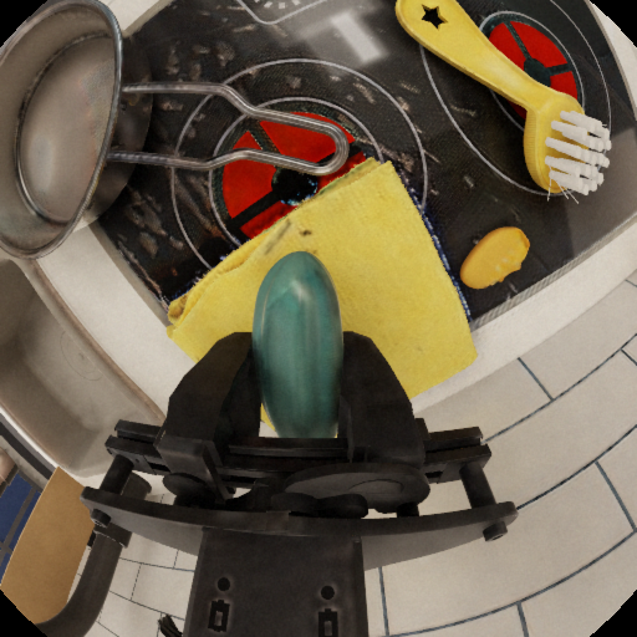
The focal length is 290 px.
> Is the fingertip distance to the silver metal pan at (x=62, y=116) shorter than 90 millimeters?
No.
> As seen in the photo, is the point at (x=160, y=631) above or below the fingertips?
Below.
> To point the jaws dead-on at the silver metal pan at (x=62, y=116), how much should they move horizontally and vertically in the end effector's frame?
Left: 102 millimeters and up: 105 millimeters.
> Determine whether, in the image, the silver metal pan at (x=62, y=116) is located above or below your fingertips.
Above.
